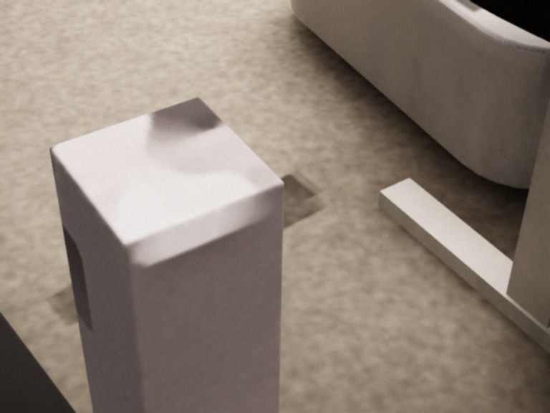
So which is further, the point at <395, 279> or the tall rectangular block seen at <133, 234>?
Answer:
point at <395, 279>
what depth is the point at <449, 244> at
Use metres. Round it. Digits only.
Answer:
1.6
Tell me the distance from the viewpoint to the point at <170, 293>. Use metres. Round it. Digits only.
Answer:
1.0
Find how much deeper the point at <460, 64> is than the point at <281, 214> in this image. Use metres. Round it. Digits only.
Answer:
0.6
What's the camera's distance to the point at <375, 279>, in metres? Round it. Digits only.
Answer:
1.5
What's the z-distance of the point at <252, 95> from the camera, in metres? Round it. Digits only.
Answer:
1.9
